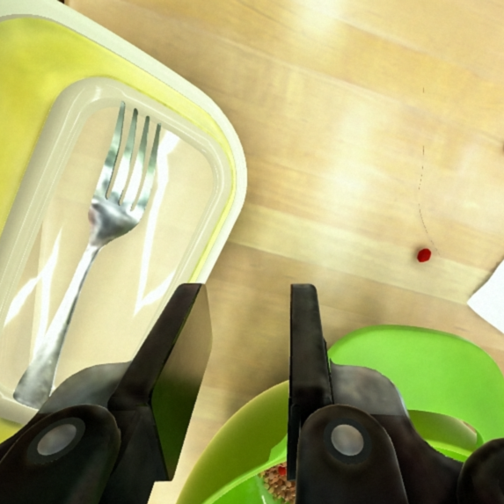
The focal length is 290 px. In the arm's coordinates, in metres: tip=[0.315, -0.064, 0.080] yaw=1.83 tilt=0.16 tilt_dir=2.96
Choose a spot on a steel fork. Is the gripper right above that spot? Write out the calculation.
Steel fork: pixel (111, 215)
Spot straight below the gripper: (256, 239)
Gap right in the picture ≈ -0.082 m
Gap up in the picture ≈ 0.016 m
Picture right, in the arm's axes = (cos(yaw), sin(yaw)) = (cos(1.83), sin(1.83)) = (-0.256, 0.967)
Picture up, in the arm's axes = (-sin(yaw), cos(yaw)) = (-0.967, -0.256)
Move = gap right · picture right + gap up · picture up = -0.082 · (-0.256, 0.967) + 0.016 · (-0.967, -0.256) = (0.006, -0.083) m
Target = tip + move = (0.315, -0.064) + (0.006, -0.083) = (0.321, -0.147) m
Distance to move = √(0.006² + (-0.083)²) = 0.083 m
Lined up (within 0.02 m)? 0.083 ≥ 0.02, so no
